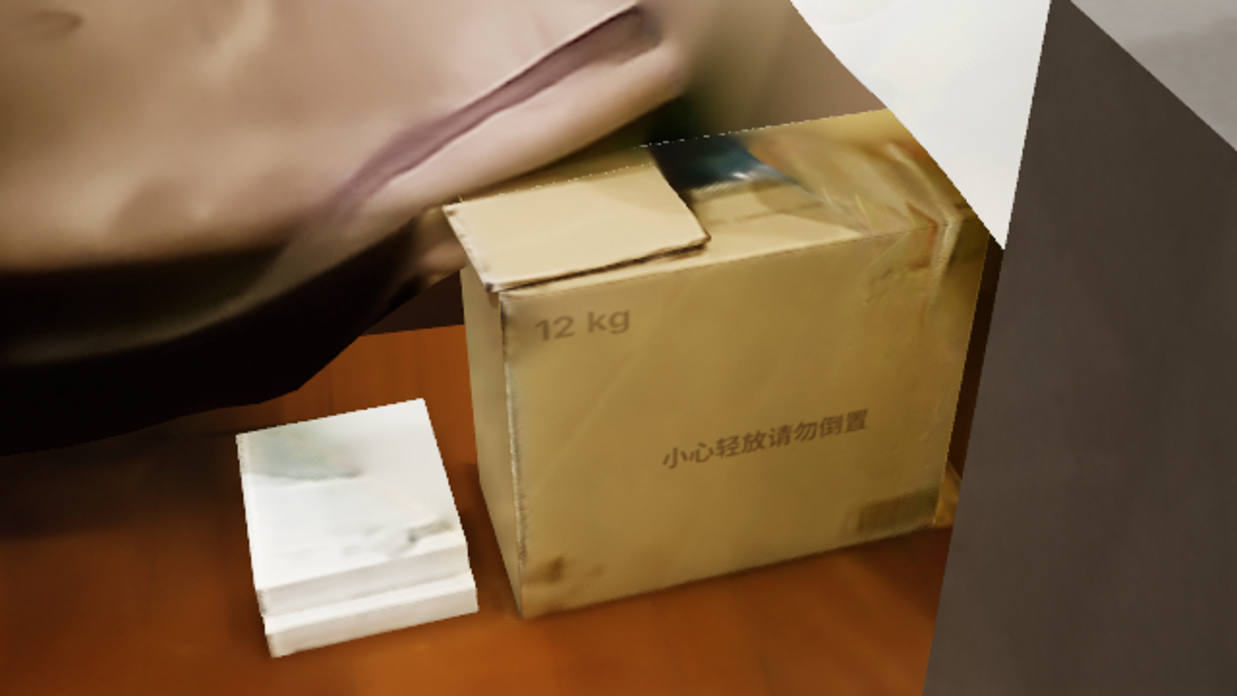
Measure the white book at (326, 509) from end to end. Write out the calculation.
Real span ≈ 12.2 cm
Edge pixels: (247, 527), (448, 482)
Span in the image = √((448 - 247)² + (527 - 482)²) = 206 px
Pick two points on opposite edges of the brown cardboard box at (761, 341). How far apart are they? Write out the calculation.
Real span ≈ 29.1 cm
Edge pixels: (473, 407), (977, 293)
Span in the image = √((977 - 473)² + (407 - 293)²) = 517 px
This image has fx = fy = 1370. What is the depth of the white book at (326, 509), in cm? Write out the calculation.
Depth = focal length × real span / span in the image = 1370 × 12.2 / 206 = 81.1 cm
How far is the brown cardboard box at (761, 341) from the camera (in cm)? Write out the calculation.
Depth = focal length × real span / span in the image = 1370 × 29.1 / 517 = 77.1 cm
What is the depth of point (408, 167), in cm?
74.4
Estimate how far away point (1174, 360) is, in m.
0.312
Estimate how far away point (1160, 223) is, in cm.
31.1
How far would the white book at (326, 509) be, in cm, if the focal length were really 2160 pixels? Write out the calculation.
Depth = focal length × real span / span in the image = 2160 × 12.2 / 206 = 127.9 cm
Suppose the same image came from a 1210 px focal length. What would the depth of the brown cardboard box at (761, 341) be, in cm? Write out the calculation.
Depth = focal length × real span / span in the image = 1210 × 29.1 / 517 = 68.1 cm
